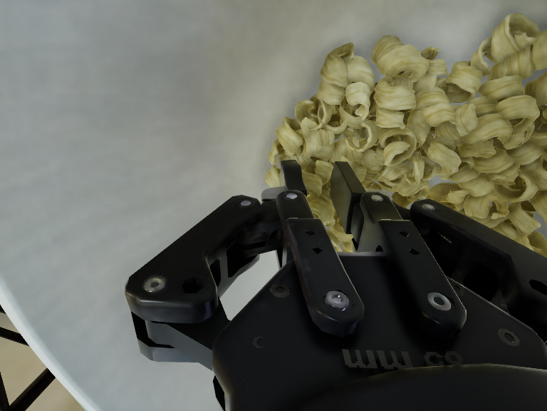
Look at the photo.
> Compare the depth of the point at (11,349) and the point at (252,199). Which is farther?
point at (11,349)
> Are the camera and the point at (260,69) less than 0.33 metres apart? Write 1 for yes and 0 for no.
1
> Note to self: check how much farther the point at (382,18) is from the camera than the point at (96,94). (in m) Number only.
0.070
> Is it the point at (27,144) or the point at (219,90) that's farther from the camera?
point at (219,90)
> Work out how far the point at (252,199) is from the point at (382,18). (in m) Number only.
0.116
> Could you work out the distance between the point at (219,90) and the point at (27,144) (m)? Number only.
0.073
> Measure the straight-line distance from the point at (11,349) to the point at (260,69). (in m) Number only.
1.330
